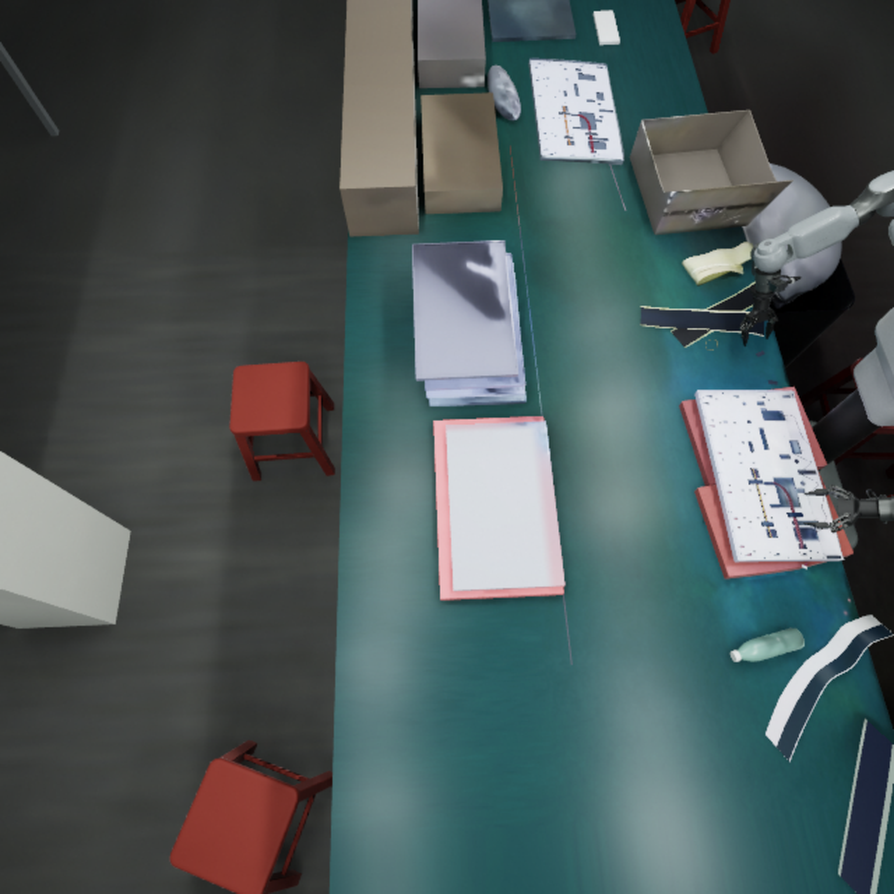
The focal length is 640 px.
Based on this photo, what's the distance between the dark strip seen at <869, 855> and the white circuit board panel seen at <753, 467> (m)? Leave out the unit.
Answer: 1.06
Of the white panel seen at <573, 99> and the white rectangular panel seen at <495, 523>, which has the smaller depth?
Answer: white rectangular panel
What's the actual width across the white rectangular panel seen at <495, 523> (m)? Leave out the unit.
Answer: 0.33
Longest side of the white rectangular panel seen at <495, 523> — how long (m)? Leave out the unit.
Answer: 0.54
